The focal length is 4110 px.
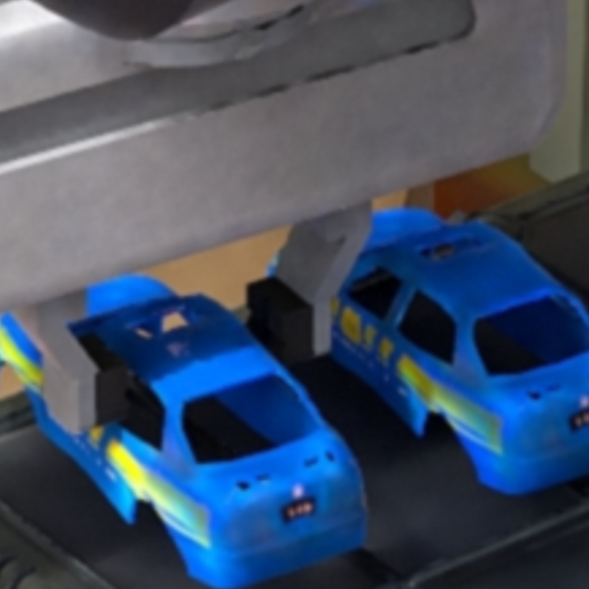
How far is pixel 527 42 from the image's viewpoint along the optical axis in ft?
3.302

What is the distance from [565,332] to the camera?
1097 millimetres

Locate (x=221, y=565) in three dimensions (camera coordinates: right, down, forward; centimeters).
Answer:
(-1.8, 6.5, 98.7)

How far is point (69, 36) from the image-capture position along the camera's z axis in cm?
93.4

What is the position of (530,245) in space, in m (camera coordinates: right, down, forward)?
(0.067, -0.014, 1.170)

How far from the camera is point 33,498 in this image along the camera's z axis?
3.468 feet

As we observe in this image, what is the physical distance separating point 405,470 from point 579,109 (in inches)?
12.33

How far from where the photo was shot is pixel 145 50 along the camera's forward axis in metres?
0.943

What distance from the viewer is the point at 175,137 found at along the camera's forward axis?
37.94 inches

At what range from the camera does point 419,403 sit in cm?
107.4

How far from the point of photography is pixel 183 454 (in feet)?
3.256

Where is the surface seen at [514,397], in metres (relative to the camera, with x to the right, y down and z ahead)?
(0.056, 0.026, 1.047)

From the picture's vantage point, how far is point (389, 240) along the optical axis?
3.685ft
